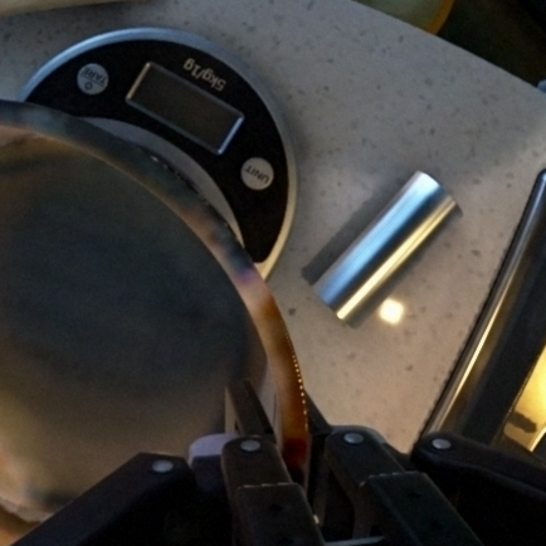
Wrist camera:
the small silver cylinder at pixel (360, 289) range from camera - 30 cm.
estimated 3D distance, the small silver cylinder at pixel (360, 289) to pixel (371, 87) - 10 cm.
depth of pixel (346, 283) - 30 cm.
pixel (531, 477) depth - 11 cm.
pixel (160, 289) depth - 23 cm.
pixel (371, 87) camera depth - 31 cm.
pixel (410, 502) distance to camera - 10 cm.
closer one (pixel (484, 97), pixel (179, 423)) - Pixel (179, 423).
